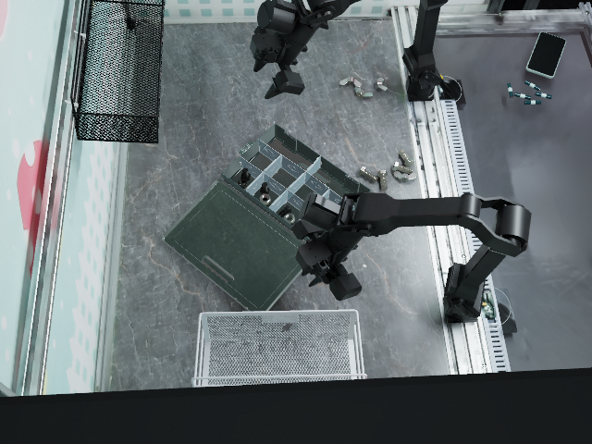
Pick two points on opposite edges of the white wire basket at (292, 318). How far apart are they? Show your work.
Physical span ~ 25.7 cm
Edges: (196, 350), (360, 341)
Apparent span = sqrt((360 - 196)**2 + (350 - 341)**2) = 164 px
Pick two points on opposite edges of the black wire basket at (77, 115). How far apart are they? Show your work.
Physical span ~ 15.6 cm
Edges: (74, 68), (160, 72)
Apparent span = sqrt((160 - 74)**2 + (72 - 68)**2) = 86 px
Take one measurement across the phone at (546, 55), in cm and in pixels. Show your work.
Physical span ~ 7.6 cm
Edges: (532, 50), (559, 60)
Apparent span = sqrt((559 - 532)**2 + (60 - 50)**2) = 29 px
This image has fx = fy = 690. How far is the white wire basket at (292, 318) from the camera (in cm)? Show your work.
Distance = focal length * physical span / apparent span = 690 * 25.7 / 164 = 108.1 cm
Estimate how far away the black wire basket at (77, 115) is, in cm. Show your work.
Distance = focal length * physical span / apparent span = 690 * 15.6 / 86 = 125.2 cm
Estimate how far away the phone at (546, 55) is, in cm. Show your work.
Distance = focal length * physical span / apparent span = 690 * 7.6 / 29 = 180.8 cm
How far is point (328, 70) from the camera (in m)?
1.84
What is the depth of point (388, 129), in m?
1.75
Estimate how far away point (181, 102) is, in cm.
177.9
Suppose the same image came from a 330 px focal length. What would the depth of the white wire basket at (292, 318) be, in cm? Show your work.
Distance = focal length * physical span / apparent span = 330 * 25.7 / 164 = 51.7 cm
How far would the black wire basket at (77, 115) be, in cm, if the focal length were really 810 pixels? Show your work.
Distance = focal length * physical span / apparent span = 810 * 15.6 / 86 = 146.9 cm
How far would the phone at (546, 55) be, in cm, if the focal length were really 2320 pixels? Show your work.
Distance = focal length * physical span / apparent span = 2320 * 7.6 / 29 = 608.0 cm
